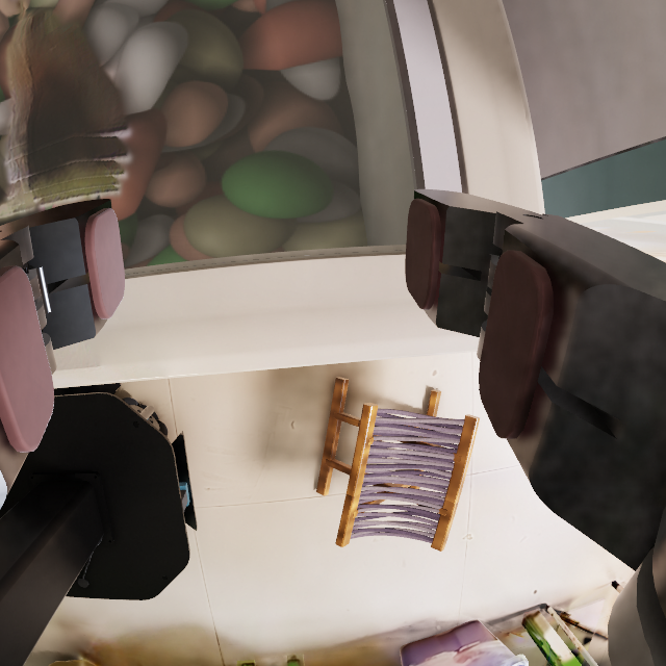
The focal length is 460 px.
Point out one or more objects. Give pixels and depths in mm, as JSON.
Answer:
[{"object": "wooden stool", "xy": [410, 431], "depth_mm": 939}]

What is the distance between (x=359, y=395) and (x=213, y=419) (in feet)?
1.246

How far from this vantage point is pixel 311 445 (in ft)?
3.847

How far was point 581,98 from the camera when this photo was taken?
29.8cm

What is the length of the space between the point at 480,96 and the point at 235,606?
139.1 centimetres

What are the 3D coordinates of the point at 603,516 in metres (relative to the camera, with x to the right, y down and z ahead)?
(0.040, 0.025, 0.055)

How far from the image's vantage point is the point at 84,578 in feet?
2.844

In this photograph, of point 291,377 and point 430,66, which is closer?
point 430,66

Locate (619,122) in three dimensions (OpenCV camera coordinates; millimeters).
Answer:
(207, -151, 263)

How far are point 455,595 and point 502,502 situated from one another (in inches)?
13.87

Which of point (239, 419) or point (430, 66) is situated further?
point (239, 419)

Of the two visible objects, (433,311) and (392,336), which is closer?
(433,311)

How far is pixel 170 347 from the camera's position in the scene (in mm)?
273

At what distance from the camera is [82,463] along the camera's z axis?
0.846 meters

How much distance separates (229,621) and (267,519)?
15.67 inches

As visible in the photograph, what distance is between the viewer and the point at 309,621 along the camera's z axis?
122.9cm

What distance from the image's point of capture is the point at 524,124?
0.953ft

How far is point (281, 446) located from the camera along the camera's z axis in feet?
3.810
